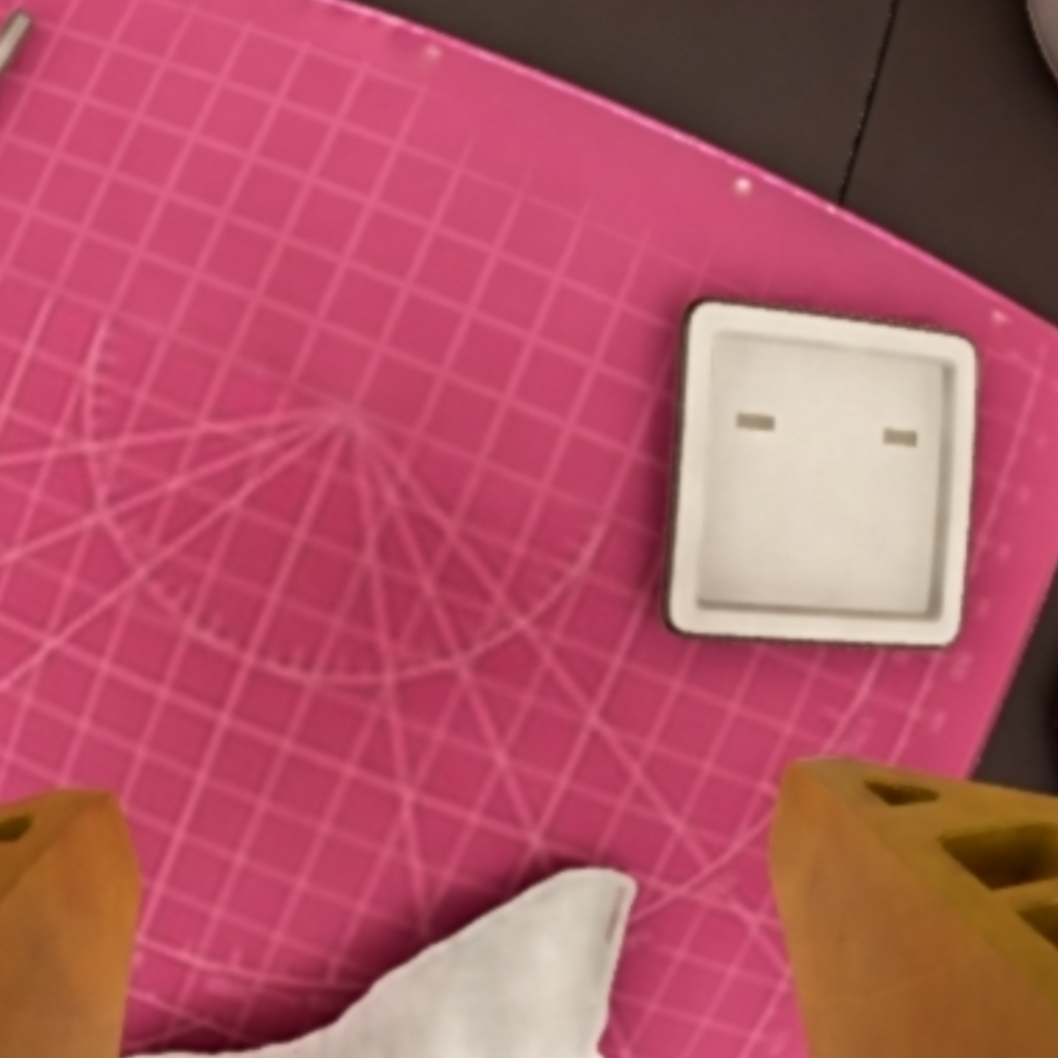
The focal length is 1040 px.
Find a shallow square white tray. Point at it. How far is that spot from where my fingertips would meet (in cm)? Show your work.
Where the fingertips would meet: at (452, 827), depth ~ 9.6 cm
Shallow square white tray: at (765, 426), depth ~ 15.1 cm
Forward = object depth - fingertip depth = 15.1 - 9.6 = 5.5 cm
Right of the fingertips ~ 4.8 cm
Down from the fingertips ~ -4.3 cm
Straight-line distance = sqrt(forward**2 + right**2 + down**2) = sqrt(5.5**2 + 4.8**2 + (-4.3)**2) = 8.5 cm
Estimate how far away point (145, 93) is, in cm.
15.1
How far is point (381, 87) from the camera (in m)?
0.152
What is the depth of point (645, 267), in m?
0.153
